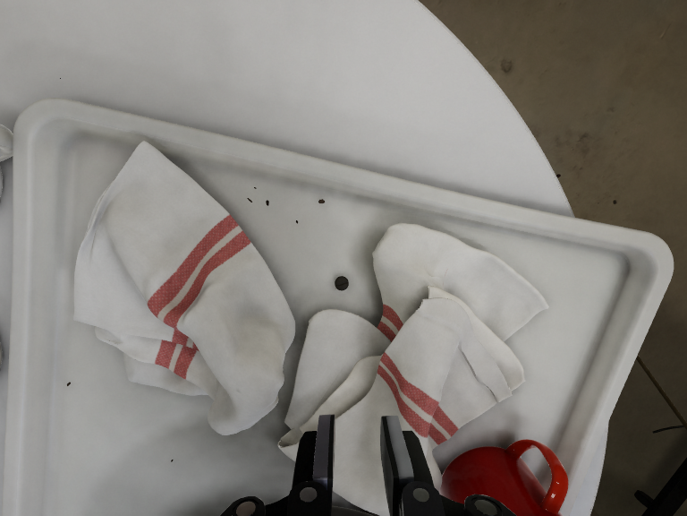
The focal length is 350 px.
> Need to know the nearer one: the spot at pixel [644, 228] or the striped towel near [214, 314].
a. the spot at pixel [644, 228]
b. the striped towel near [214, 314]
b
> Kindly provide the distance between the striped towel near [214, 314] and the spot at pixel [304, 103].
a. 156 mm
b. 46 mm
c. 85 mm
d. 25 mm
a
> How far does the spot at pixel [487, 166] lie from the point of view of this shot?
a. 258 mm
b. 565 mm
a
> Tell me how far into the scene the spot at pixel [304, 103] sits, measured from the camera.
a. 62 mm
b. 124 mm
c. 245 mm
c
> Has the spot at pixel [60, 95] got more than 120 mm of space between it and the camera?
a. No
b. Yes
b
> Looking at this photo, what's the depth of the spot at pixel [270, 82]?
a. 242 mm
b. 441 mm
a
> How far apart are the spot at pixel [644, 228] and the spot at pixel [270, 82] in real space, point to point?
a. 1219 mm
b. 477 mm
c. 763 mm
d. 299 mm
a
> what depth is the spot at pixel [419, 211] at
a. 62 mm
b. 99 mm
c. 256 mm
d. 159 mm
c
